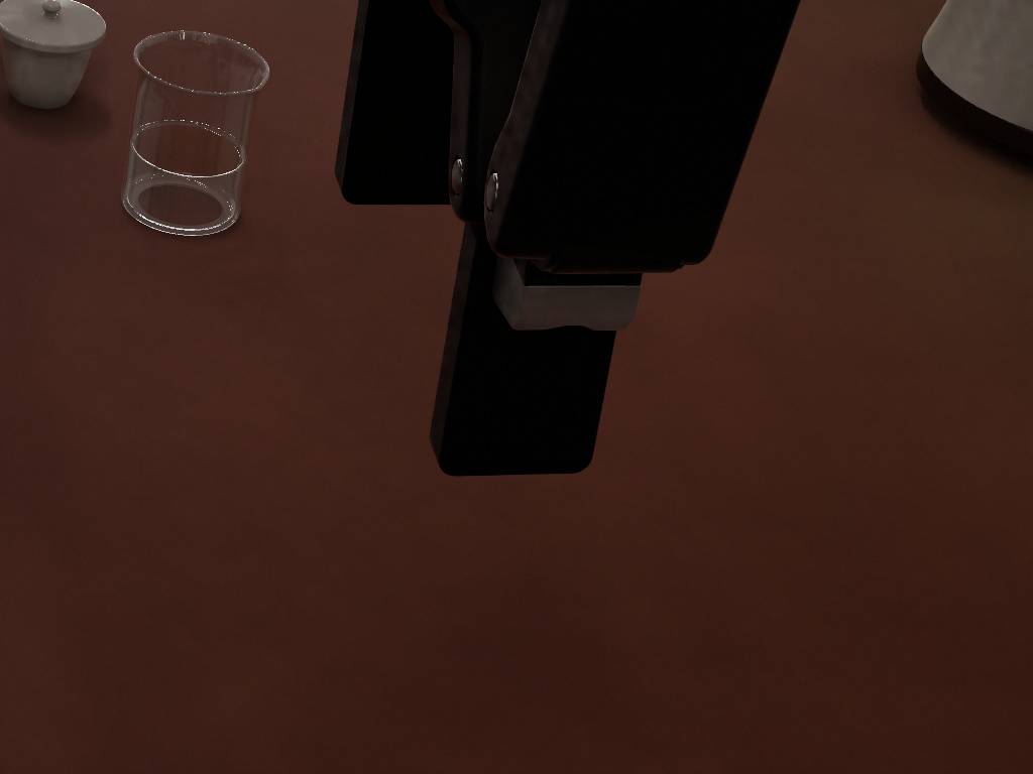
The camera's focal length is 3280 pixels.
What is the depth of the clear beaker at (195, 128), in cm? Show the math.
Actual size: about 9.0 cm
Endpoints: (186, 235), (204, 32)
Apparent size = sqrt((204 - 186)^2 + (235 - 32)^2) = 204 px
Depth = focal length * actual size / apparent size = 3280 * 9.0 / 204 = 144.7 cm
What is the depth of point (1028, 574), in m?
1.311
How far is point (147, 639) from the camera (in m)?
1.166
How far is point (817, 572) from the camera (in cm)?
128.4
